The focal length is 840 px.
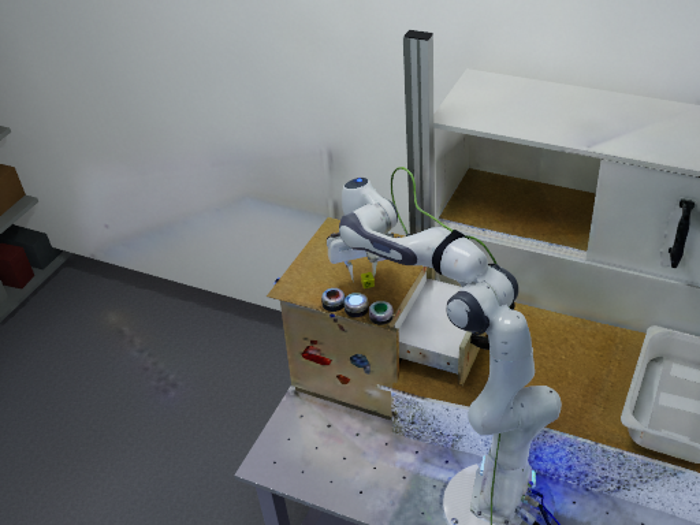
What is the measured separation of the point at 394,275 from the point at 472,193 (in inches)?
18.64

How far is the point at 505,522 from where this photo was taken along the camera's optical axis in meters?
2.35

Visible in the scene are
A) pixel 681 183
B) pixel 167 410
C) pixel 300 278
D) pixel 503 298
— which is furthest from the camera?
pixel 167 410

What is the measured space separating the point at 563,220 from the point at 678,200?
464 millimetres

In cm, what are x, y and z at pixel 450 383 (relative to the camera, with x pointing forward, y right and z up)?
(256.0, 30.6, -36.8)

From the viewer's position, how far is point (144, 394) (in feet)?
12.97

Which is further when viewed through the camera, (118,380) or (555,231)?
(118,380)

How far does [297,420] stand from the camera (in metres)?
2.74

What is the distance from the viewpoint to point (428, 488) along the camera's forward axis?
2.50 metres

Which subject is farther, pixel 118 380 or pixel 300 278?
pixel 118 380

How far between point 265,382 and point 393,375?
1.50m

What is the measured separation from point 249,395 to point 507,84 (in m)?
1.96

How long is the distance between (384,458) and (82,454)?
1720mm

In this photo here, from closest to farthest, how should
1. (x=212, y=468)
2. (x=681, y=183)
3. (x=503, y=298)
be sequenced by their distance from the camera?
(x=503, y=298) → (x=681, y=183) → (x=212, y=468)

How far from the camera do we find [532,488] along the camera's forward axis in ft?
7.98

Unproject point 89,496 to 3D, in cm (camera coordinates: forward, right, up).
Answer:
(354.1, -109.7, -98.7)

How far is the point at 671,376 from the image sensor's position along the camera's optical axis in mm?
2510

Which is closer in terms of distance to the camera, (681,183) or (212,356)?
(681,183)

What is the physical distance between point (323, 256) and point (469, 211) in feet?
1.69

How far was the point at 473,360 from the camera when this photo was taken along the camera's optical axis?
2.60 meters

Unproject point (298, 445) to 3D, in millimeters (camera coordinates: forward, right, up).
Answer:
(2663, -162, -578)

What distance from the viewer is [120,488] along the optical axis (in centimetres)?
356.0

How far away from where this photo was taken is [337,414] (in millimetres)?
2743
